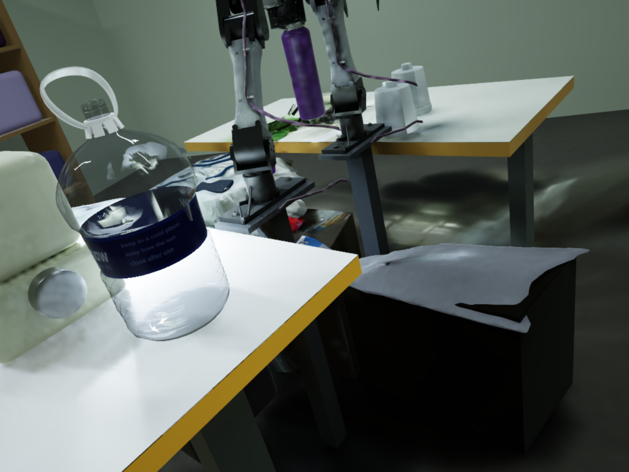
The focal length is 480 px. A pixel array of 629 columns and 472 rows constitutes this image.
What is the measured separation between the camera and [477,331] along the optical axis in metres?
1.086

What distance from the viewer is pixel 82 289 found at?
738 mm

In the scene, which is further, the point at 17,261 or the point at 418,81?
the point at 418,81

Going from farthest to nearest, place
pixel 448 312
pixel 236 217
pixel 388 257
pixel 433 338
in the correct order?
pixel 388 257
pixel 433 338
pixel 448 312
pixel 236 217

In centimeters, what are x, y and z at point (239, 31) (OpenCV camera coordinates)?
(-15.7, -43.0, 99.8)

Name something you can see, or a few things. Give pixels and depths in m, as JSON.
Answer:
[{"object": "dark navy power bank", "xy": [212, 186], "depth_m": 1.598}, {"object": "light grey sheet", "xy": [409, 269], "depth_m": 1.199}, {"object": "large clear bottle", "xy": [145, 177], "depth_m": 0.564}, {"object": "purple thermos", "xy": [292, 34], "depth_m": 1.426}]

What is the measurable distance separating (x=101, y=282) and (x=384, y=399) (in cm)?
93.1

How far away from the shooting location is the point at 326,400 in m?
1.245

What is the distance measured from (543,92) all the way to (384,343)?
2.936 ft

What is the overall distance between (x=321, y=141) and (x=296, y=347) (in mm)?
658

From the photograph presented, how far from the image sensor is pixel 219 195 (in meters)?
1.517

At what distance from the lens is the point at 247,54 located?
0.989 metres

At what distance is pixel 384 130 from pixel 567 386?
2.856 ft

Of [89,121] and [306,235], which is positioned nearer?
[89,121]

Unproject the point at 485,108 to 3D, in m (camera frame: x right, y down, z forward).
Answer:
(0.512, -0.382, 1.425)

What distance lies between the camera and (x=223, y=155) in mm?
1747

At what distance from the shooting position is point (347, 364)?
1.531 meters

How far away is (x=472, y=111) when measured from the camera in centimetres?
142.6
